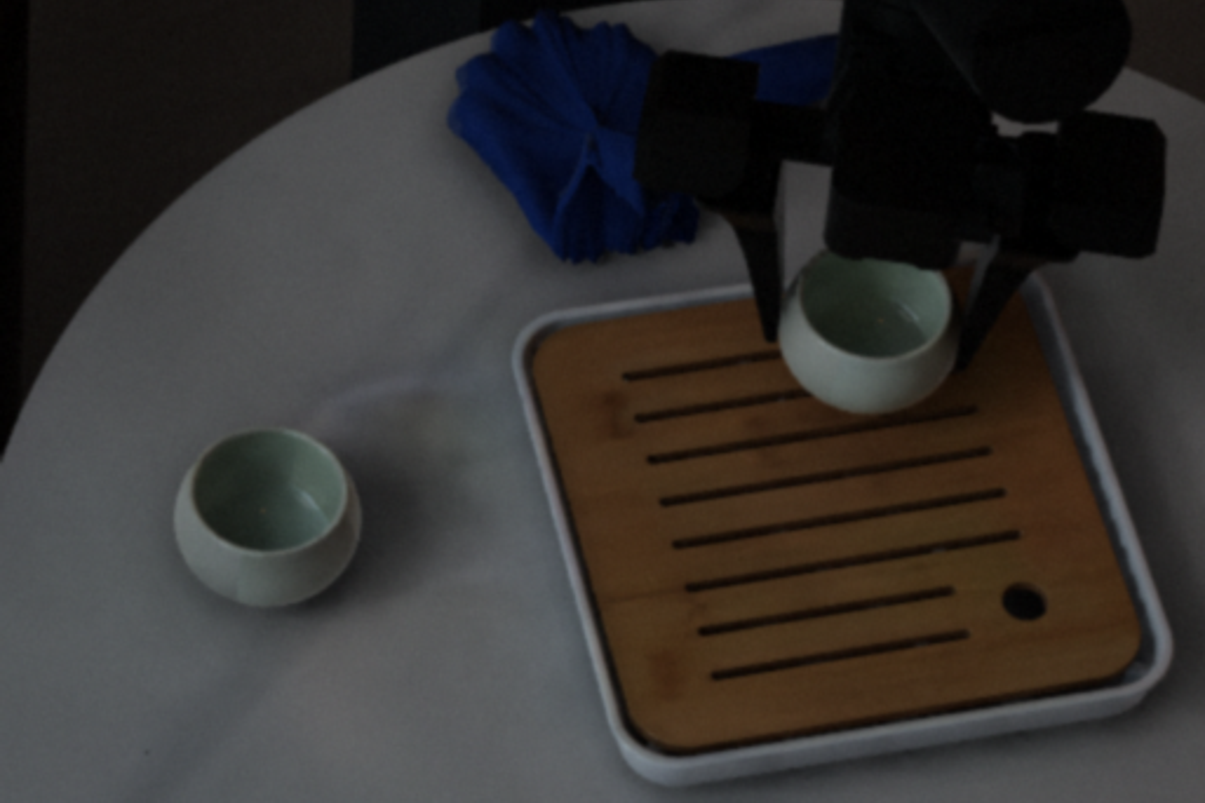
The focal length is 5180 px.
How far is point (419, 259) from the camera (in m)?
1.96
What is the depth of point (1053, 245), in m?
1.83
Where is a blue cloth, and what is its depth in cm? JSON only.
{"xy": [529, 81], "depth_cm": 199.7}
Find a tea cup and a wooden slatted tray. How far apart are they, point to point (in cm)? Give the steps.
Tea cup: pixel (297, 529), depth: about 187.5 cm
Wooden slatted tray: pixel (1048, 550), depth: about 187.4 cm
Offset in the image plane: about 27.2 cm
Depth offset = 187.5 - 187.4 = 0.1 cm
Distance = sqrt(offset in the image plane^2 + depth offset^2) = sqrt(27.2^2 + 0.1^2) = 27.2 cm
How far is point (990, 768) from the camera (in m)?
1.84
